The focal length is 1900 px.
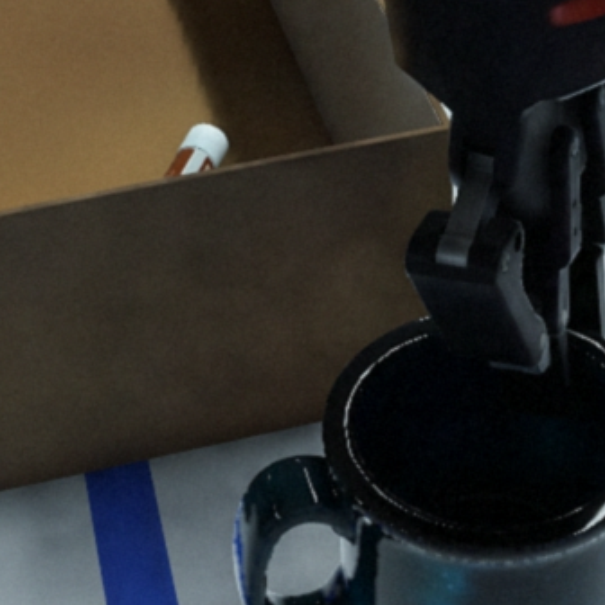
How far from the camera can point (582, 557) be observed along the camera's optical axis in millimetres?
552

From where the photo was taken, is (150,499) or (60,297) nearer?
(60,297)

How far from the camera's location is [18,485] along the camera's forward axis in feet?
2.259

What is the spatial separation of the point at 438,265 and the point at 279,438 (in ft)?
0.664

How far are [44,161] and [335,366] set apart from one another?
206 mm

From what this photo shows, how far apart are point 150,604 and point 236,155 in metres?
0.246

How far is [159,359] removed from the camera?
668 millimetres

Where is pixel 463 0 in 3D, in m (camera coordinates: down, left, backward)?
(-0.078, -0.042, -0.493)

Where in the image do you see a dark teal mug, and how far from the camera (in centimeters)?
[434, 577], 55.6 centimeters

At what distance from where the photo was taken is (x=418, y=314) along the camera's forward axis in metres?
0.685

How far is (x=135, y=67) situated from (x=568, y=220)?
377 millimetres

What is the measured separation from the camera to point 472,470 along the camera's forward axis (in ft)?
2.129

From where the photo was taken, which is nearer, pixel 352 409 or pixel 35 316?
pixel 352 409

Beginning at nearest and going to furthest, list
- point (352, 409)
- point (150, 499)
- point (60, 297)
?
1. point (352, 409)
2. point (60, 297)
3. point (150, 499)

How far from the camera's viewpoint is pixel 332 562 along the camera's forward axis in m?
0.656

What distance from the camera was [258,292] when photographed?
2.166ft

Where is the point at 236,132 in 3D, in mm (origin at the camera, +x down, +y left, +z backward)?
(-75, 29, -839)

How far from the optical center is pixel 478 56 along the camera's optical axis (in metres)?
0.502
